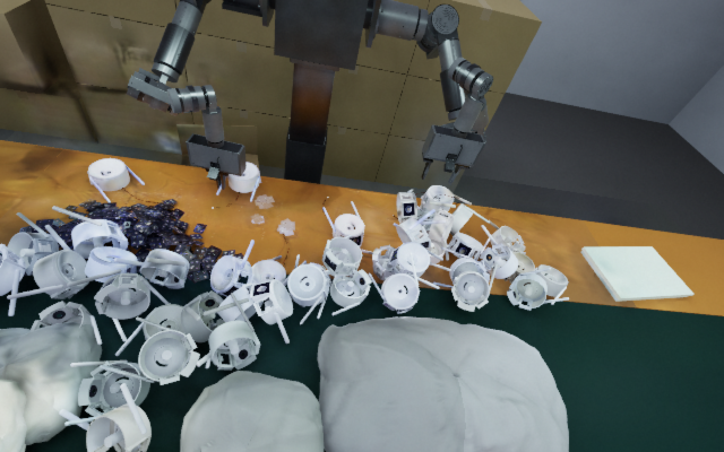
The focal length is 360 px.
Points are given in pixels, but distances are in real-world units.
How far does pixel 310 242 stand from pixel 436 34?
777 mm

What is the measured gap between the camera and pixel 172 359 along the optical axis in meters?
0.751

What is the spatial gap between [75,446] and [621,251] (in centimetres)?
171.0

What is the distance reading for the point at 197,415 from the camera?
26.35 inches

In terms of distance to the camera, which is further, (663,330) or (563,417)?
(663,330)

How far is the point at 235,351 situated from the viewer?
801mm

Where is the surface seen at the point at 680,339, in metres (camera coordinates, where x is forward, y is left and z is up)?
(1.171, -1.035, -0.370)

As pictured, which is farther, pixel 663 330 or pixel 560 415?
pixel 663 330

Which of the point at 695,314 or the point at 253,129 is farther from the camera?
the point at 253,129

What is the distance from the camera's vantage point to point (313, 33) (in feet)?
3.738

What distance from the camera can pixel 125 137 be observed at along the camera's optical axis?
7.296 feet

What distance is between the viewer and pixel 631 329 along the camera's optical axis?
45.57 inches

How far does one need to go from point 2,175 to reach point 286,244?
851mm

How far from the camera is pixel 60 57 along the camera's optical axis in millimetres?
2112

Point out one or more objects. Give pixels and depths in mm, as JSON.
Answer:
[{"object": "housing", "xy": [277, 306], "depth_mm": 834}]

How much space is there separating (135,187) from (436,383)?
3.442 ft

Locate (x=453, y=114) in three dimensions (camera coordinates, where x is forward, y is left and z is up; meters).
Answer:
(1.176, -0.297, 0.364)

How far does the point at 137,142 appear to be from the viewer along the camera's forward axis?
225.6 centimetres
